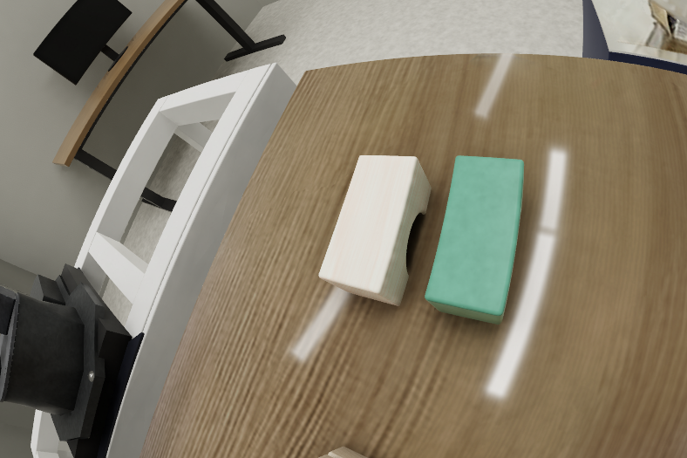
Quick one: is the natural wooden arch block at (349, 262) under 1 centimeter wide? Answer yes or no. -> No
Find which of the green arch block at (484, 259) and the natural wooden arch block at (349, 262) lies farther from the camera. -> The natural wooden arch block
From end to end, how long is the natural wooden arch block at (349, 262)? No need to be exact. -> 6 centimeters
